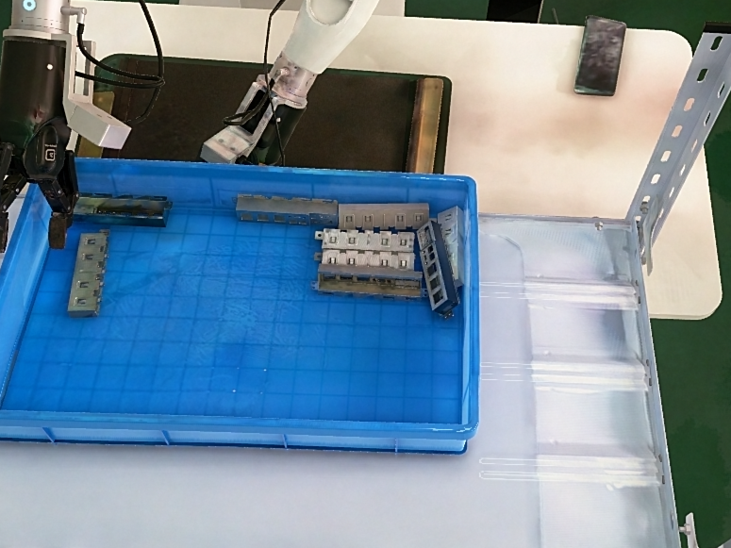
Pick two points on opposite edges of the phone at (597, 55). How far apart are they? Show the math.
Real size: about 7.5 cm
Edge pixels: (580, 53), (620, 60)
Apparent size = sqrt((620 - 580)^2 + (60 - 53)^2) = 41 px
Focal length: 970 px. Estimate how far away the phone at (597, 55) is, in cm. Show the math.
Depth = focal length * real size / apparent size = 970 * 7.5 / 41 = 177.4 cm
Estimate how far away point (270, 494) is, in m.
1.017
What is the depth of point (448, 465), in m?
1.051
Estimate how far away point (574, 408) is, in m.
1.103
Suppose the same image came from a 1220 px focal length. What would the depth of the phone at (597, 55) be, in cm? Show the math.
Depth = focal length * real size / apparent size = 1220 * 7.5 / 41 = 223.2 cm
